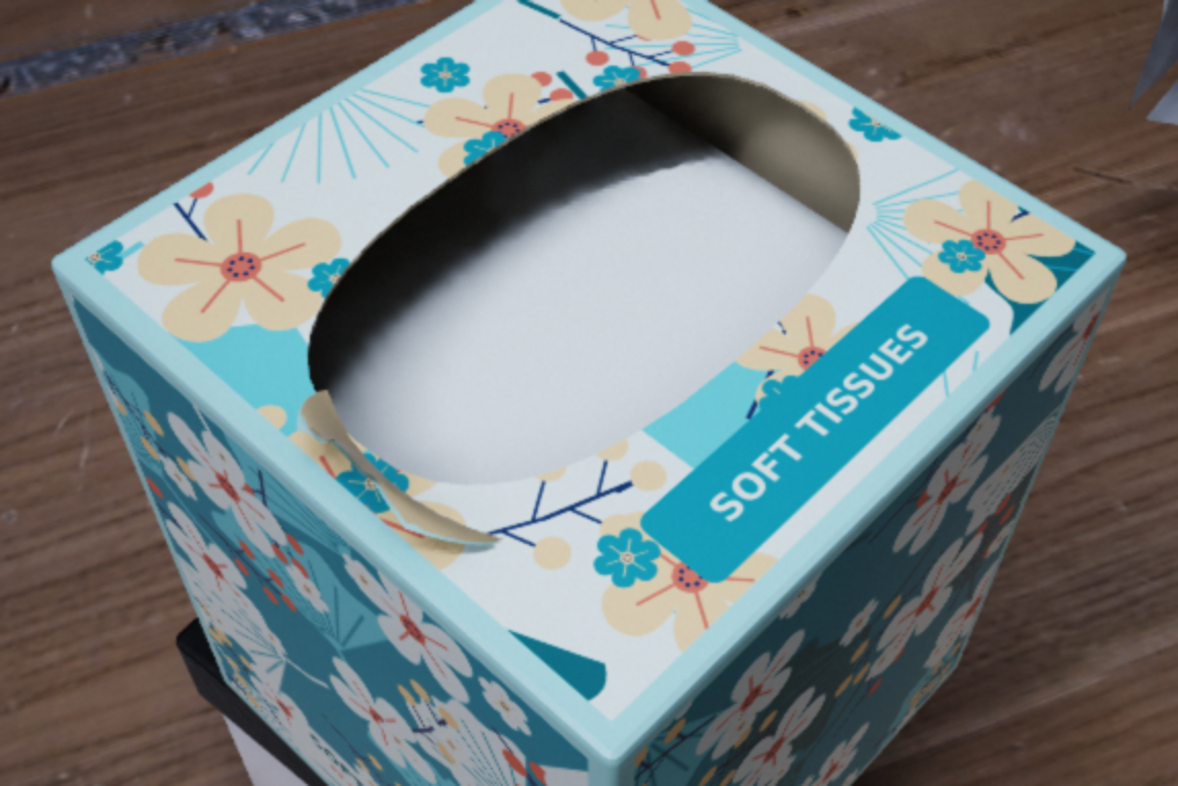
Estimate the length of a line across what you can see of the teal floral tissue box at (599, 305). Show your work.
Real span ≈ 15.5 cm
Edge pixels: (318, 774), (761, 35)
Apparent span = sqrt((761 - 318)^2 + (774 - 35)^2) = 862 px
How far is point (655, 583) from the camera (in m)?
0.18
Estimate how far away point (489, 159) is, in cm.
26.4
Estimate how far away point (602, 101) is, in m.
0.27
